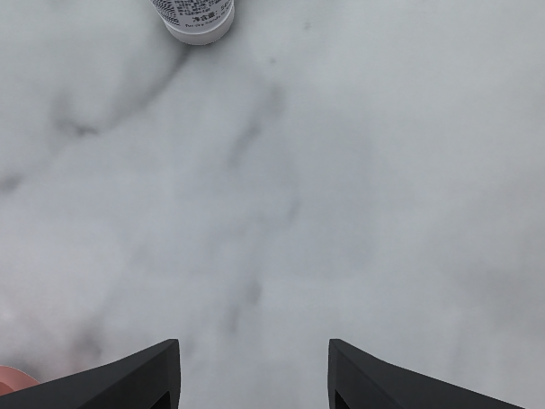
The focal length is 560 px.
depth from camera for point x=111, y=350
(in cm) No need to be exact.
24 cm.
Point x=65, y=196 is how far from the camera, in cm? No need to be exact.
The camera is 25 cm from point x=65, y=196.
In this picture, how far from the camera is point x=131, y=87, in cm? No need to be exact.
26 cm.
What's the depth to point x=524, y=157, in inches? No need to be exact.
10 in, roughly.
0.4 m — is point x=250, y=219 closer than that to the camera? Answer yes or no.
Yes.
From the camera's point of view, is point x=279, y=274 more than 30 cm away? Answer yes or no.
No.
